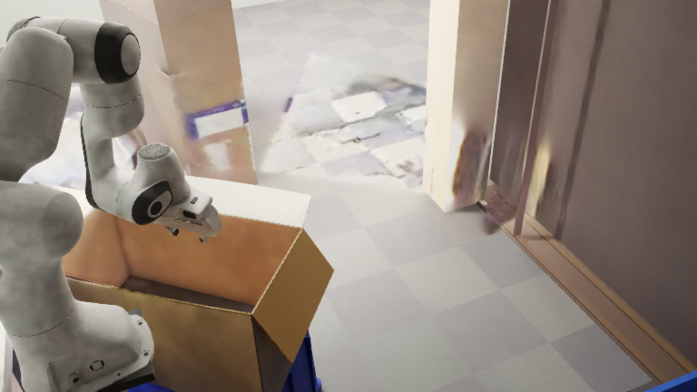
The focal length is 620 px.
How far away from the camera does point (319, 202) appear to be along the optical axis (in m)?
2.612

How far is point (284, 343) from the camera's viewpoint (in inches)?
54.66

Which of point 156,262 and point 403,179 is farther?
point 403,179

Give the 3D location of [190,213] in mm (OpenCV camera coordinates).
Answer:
(-363, 41, 1433)

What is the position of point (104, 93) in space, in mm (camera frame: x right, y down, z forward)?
(-448, -190, 1149)

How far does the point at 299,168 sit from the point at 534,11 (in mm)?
1213

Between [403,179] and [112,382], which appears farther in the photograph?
[403,179]

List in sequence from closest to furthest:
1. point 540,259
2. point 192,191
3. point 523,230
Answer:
point 192,191, point 540,259, point 523,230

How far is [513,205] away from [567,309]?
0.572 metres

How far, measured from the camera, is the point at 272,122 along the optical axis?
3.194 meters

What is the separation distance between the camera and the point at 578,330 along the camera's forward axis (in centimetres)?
200.0

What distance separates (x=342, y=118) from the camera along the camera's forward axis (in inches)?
125.96

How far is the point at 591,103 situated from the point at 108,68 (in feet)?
5.018

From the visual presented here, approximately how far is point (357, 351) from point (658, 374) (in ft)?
2.937

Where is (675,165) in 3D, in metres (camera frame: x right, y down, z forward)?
(0.916, -0.085, 1.748)

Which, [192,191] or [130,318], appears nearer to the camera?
[130,318]

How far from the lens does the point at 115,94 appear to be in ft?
3.798

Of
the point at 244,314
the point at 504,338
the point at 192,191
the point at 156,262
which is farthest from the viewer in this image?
the point at 504,338

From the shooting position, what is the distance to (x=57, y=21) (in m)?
1.033

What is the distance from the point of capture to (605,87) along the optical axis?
1924 millimetres

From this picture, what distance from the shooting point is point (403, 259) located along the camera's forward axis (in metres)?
2.308

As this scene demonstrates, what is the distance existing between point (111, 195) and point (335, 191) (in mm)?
1412

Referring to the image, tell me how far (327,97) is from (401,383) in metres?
1.907
